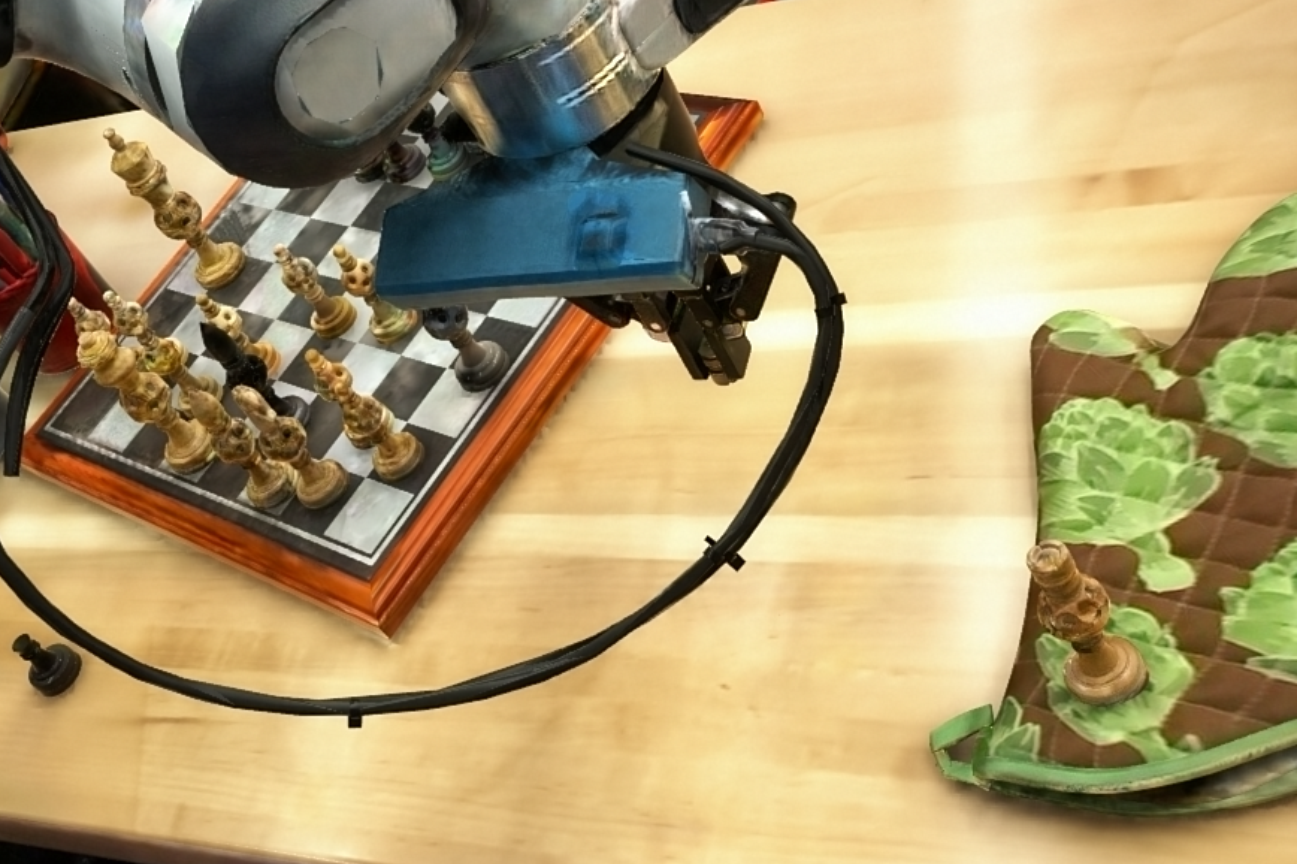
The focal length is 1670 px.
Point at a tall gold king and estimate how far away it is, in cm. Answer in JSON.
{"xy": [157, 190], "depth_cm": 104.3}
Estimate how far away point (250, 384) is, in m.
0.94
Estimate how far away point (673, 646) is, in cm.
78.0
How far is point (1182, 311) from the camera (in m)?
0.76
